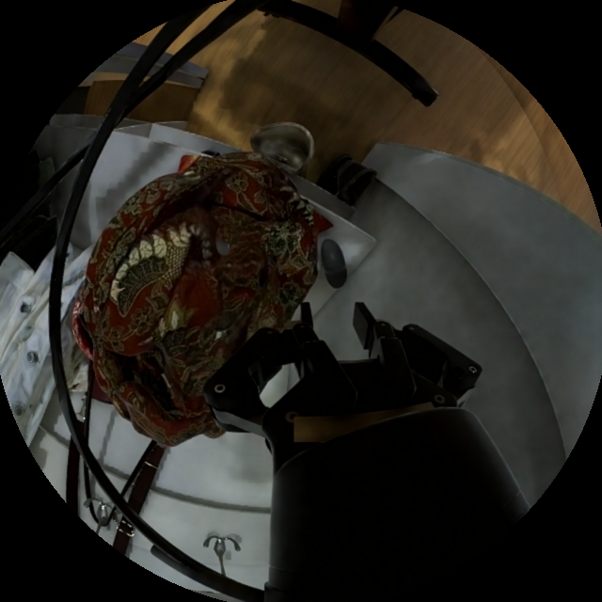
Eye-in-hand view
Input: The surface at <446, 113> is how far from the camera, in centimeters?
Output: 43.2 centimeters
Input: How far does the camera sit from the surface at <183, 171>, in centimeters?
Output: 29.2 centimeters
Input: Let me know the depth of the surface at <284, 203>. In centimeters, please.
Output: 34.6 centimeters
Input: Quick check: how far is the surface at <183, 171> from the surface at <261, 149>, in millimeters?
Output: 249 millimeters
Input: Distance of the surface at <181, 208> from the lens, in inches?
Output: 10.2 inches
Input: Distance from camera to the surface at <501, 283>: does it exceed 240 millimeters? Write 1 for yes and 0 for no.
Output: 0
